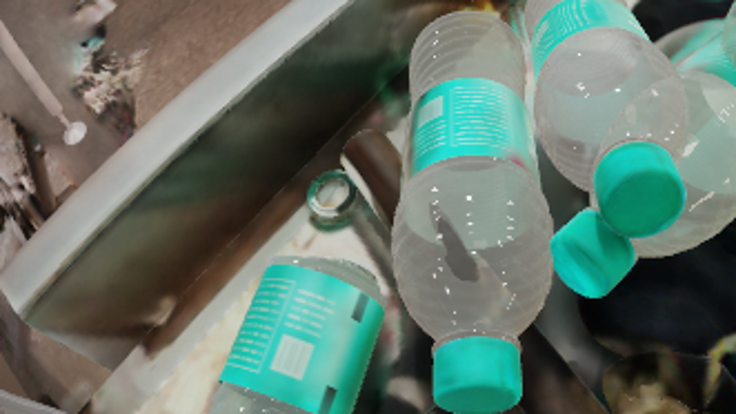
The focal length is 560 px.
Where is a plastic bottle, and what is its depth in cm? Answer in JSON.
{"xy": [608, 72], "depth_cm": 20.9}
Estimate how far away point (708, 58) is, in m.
0.243
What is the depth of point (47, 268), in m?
0.193
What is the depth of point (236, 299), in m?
0.275
